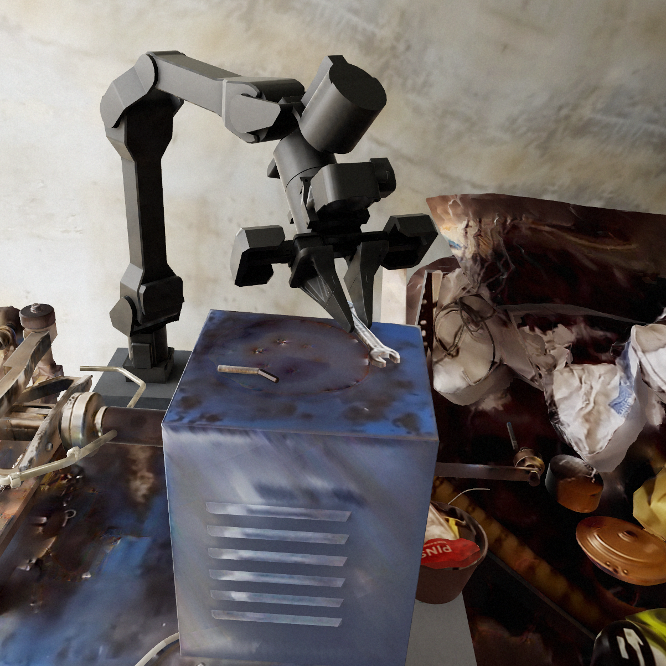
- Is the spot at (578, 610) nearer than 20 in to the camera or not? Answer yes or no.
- No.
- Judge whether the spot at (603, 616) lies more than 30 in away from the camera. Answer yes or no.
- Yes.
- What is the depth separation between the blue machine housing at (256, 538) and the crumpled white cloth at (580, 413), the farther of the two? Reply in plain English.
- About 30.2 in.
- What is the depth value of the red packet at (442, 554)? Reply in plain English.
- The camera is 37.5 in from the red packet at (442, 554).
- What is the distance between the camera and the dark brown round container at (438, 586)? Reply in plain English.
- It's roughly 38.2 in from the lens.
